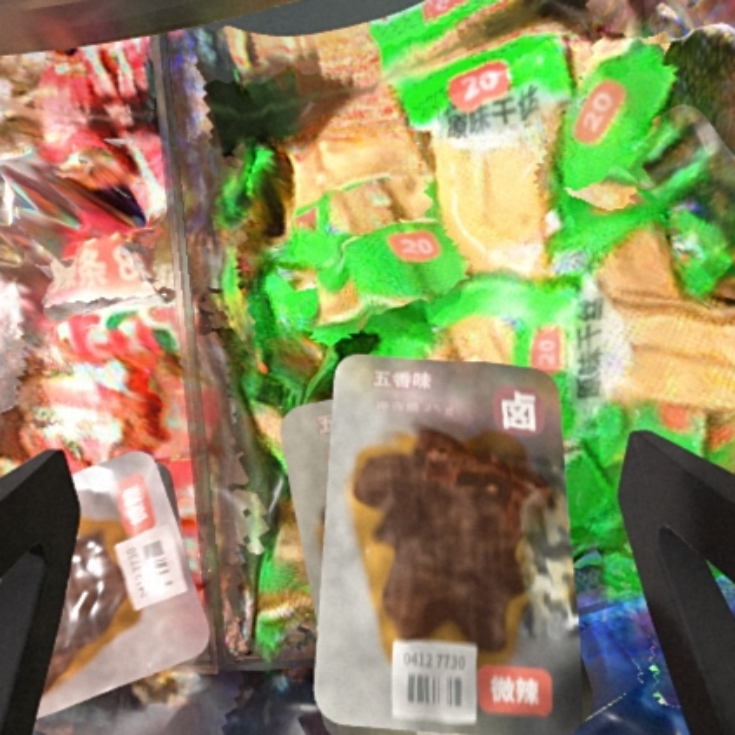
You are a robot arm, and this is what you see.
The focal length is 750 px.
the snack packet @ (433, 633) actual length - 4.4 in
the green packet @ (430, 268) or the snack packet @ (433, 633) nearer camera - The snack packet
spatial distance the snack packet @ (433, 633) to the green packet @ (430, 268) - 5.3 in
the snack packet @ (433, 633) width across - 3.0 in
